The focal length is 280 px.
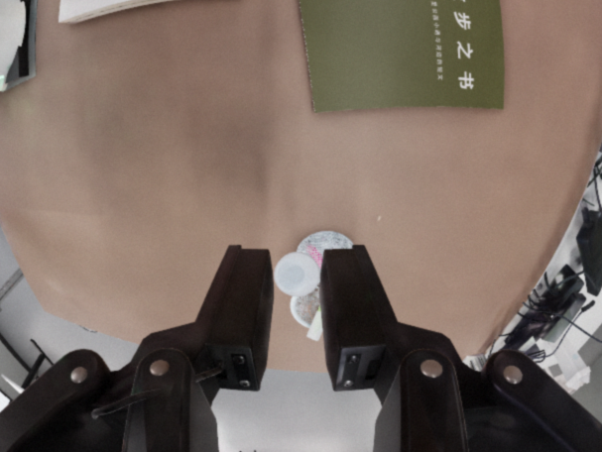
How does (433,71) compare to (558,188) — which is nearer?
(433,71)

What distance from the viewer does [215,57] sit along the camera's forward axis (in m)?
0.252

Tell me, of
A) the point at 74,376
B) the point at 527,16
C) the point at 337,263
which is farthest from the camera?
the point at 527,16

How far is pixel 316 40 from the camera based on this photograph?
0.235 metres

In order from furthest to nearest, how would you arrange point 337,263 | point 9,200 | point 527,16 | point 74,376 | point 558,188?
point 9,200, point 558,188, point 527,16, point 337,263, point 74,376

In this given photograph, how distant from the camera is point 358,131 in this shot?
29.4 centimetres

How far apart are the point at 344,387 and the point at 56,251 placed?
0.601 meters

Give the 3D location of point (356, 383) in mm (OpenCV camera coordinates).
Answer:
(14, 40, 62)

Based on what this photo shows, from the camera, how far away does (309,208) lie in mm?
346

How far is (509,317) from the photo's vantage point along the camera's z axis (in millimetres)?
476

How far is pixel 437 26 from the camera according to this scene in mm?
216

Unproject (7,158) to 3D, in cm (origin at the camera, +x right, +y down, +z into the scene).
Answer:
(-54.5, -12.6, 29.2)

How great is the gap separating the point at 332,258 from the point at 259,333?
1.52 inches

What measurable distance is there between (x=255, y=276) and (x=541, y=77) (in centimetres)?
43.1

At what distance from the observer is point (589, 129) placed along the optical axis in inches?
10.10

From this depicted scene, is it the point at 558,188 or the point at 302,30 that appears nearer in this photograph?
the point at 302,30

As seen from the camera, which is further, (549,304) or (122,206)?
(549,304)

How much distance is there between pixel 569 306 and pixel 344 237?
21.63 inches

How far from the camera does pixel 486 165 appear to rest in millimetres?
307

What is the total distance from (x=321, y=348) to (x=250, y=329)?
49.2cm

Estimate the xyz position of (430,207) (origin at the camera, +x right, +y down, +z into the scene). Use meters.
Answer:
(0.174, -0.024, 0.342)

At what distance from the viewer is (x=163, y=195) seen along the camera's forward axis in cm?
33.8

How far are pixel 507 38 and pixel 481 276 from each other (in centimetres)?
37.6
